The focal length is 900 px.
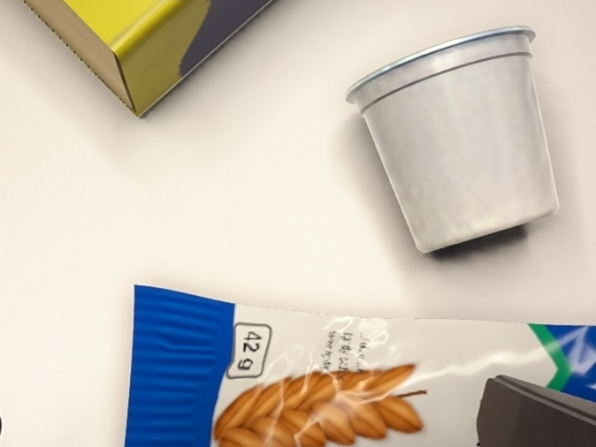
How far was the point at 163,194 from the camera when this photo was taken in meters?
0.253

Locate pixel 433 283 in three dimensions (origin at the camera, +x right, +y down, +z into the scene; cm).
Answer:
(3.7, 1.6, 25.0)

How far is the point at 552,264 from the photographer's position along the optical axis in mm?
252

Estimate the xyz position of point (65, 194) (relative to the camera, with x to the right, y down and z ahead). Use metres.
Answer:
(-0.065, -0.008, 0.252)

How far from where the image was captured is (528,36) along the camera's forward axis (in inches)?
9.00

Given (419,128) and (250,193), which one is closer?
(419,128)

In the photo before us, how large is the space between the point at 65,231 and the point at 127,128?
3.4cm

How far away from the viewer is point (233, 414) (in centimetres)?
21.0

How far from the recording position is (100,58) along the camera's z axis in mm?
239

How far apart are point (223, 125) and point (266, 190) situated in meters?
0.023

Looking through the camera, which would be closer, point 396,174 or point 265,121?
point 396,174

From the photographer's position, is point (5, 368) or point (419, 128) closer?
point (419, 128)

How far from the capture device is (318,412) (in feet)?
0.680

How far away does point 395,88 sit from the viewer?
0.219 meters

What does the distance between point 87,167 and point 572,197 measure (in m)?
0.137

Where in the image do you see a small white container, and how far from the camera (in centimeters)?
[479,163], 21.5 centimeters

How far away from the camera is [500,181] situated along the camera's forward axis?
21.6 cm

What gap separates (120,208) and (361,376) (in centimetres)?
8.6
